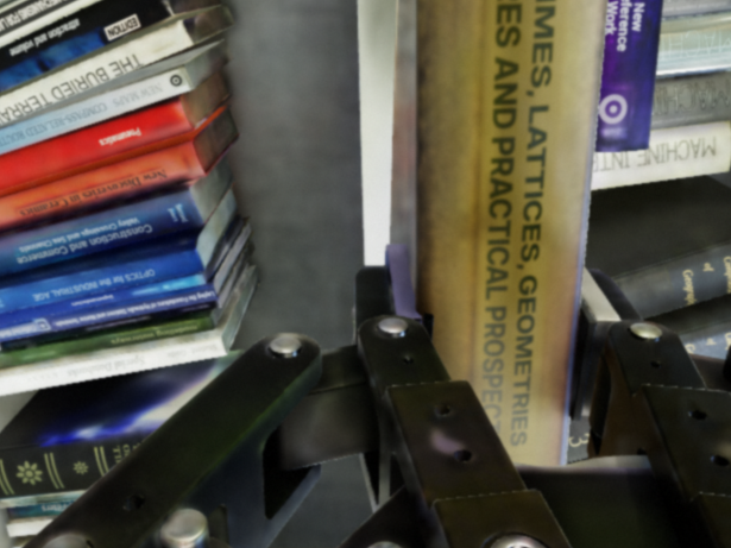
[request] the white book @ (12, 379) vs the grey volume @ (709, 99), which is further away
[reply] The white book
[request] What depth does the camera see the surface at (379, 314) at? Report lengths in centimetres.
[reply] About 13.9 cm
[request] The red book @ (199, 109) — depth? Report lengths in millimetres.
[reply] About 603 mm
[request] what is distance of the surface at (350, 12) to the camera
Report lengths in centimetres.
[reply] About 68.5 cm
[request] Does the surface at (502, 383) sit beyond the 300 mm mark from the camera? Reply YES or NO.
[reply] NO
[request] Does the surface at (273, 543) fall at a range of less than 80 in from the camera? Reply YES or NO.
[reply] YES
